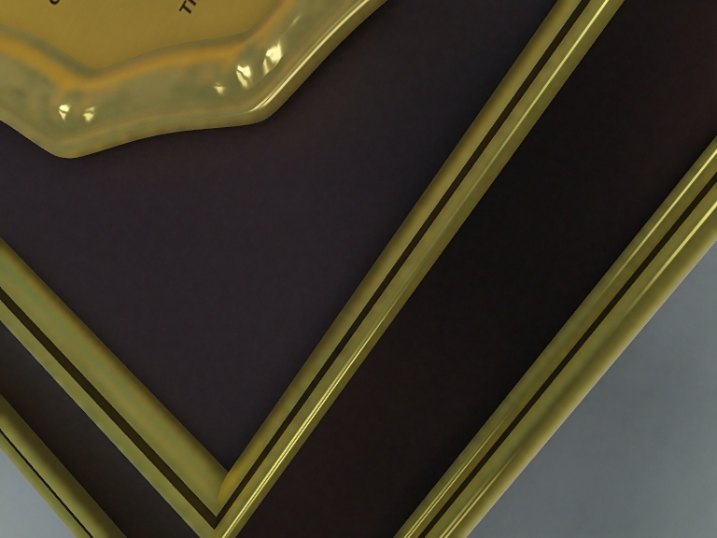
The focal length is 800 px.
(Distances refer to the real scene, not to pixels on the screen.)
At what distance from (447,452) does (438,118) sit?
0.050m

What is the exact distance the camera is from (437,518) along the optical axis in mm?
118

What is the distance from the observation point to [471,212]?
0.360 ft

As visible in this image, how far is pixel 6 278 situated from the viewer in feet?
0.487

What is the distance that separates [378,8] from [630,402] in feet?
0.381

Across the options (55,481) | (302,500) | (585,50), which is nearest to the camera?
(585,50)

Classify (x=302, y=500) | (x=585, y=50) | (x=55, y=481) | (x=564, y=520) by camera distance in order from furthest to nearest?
(x=564, y=520) → (x=55, y=481) → (x=302, y=500) → (x=585, y=50)

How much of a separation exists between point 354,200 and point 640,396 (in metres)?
0.102

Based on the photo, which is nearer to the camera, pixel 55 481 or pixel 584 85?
pixel 584 85

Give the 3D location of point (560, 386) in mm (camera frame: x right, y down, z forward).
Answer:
(28, 16, 110)

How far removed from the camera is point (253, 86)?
12.1 cm

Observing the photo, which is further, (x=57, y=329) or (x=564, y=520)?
(x=564, y=520)

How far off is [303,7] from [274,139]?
21 mm

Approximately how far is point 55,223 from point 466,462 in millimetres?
87

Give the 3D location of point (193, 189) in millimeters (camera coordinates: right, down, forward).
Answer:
(-28, -14, 135)

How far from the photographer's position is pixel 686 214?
0.103 meters

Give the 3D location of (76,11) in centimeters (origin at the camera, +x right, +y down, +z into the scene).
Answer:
(-5.1, -4.7, 14.4)

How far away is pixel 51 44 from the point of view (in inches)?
5.78

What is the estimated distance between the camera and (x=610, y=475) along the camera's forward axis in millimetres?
191

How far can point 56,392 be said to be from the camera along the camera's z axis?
146 millimetres

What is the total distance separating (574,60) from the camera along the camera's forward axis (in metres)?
0.102

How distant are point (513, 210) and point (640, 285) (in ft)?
0.064
